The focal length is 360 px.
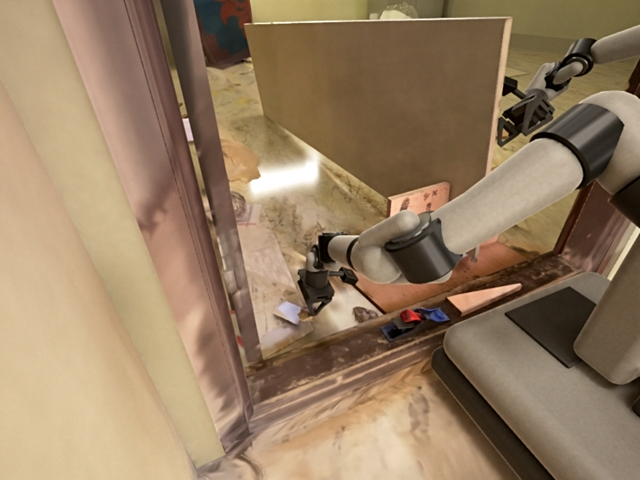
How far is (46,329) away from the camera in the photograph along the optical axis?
10.18 inches

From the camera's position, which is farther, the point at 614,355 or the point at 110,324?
the point at 614,355

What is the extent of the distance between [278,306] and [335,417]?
0.35 metres

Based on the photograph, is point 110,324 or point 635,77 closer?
point 110,324

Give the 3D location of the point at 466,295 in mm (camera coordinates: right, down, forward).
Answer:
(387, 148, 938)

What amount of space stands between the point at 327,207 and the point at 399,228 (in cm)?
108.4

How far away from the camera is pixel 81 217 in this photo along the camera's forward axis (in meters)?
0.38

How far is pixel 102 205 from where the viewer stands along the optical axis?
0.38m

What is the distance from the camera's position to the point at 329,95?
1.55 m

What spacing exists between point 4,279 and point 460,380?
2.489 ft

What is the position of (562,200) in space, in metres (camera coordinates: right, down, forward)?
(1.053, -0.172, 1.541)

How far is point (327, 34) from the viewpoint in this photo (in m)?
1.38

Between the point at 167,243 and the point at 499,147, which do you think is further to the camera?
the point at 499,147

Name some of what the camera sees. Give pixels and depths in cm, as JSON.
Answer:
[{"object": "large flat board", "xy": [437, 97], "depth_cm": 94.3}, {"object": "tan wooden strip", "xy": [464, 301], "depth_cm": 92.2}, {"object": "white rectangular slab", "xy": [289, 312], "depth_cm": 101.3}]

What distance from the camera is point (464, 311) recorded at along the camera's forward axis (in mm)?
894

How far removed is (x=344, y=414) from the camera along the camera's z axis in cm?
79.1

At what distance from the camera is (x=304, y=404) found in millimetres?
742

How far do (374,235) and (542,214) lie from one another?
4.141 feet
